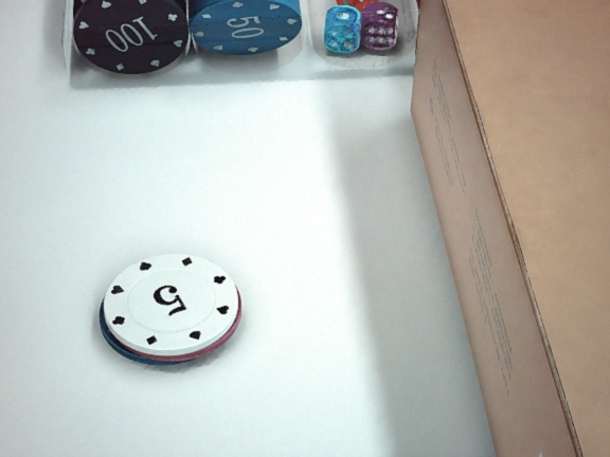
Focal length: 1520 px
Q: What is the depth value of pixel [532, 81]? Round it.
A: Roughly 0.42 m from the viewpoint.
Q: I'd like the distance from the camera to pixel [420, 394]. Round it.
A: 0.43 m.
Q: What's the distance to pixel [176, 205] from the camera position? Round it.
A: Roughly 0.49 m from the viewpoint.
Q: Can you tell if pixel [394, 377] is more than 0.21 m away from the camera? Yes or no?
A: Yes.
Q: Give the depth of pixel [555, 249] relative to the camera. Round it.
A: Approximately 0.38 m.
